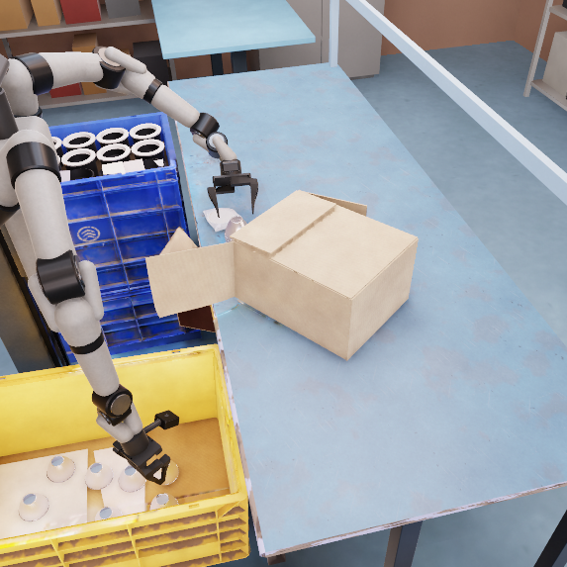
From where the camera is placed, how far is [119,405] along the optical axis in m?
1.17

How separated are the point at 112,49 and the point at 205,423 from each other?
1.00m

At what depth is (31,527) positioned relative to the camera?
4.520 feet

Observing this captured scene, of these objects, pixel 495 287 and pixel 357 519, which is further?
pixel 495 287

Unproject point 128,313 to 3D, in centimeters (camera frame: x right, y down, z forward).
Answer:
(-60.1, 11.6, 226.8)

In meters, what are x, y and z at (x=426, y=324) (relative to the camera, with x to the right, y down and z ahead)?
(0.325, 0.093, 1.324)

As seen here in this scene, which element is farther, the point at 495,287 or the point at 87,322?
the point at 495,287

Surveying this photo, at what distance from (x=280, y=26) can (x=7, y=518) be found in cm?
249.9

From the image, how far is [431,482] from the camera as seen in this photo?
101.9 cm

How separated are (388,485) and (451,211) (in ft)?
2.97

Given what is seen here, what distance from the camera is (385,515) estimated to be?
97.6 centimetres

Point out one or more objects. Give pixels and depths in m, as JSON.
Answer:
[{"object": "yellow plastic crate", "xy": [24, 423], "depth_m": 1.455}, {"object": "translucent dome-shaped cover", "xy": [55, 469], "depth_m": 1.453}, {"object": "brown open cardboard carton", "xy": [278, 272], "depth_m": 1.247}]

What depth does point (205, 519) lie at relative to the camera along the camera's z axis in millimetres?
1179

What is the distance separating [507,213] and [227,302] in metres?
2.15

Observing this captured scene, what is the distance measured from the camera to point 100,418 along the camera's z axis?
121.2cm

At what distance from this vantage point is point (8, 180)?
1120 millimetres

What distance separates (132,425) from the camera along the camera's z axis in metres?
1.24

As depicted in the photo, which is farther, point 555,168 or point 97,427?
point 97,427
